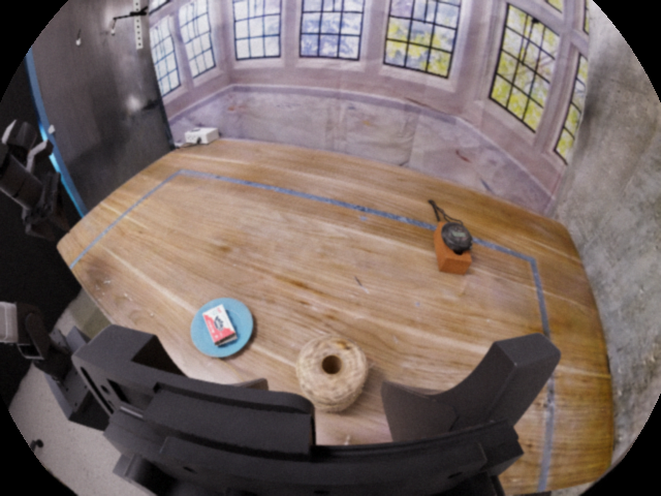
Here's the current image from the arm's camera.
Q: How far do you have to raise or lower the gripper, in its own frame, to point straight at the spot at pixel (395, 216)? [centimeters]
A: 2.5 cm up
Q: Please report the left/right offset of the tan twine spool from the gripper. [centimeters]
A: 1.1 cm to the right
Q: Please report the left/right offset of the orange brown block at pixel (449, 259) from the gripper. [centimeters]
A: 21.2 cm to the right
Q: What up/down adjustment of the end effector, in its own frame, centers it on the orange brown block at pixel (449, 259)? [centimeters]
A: 1.7 cm down
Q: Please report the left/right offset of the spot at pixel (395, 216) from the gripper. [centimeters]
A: 14.7 cm to the right
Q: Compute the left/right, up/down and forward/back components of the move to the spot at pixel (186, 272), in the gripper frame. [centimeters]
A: 26.1 cm to the left; 4.3 cm down; 26.5 cm forward
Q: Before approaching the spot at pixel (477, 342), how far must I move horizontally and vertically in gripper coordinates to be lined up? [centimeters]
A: 23.5 cm to the right; 11.4 cm down
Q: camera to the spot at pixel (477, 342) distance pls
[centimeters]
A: 32.3 cm
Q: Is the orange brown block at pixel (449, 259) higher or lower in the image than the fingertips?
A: higher
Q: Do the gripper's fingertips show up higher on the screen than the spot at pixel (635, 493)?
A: yes
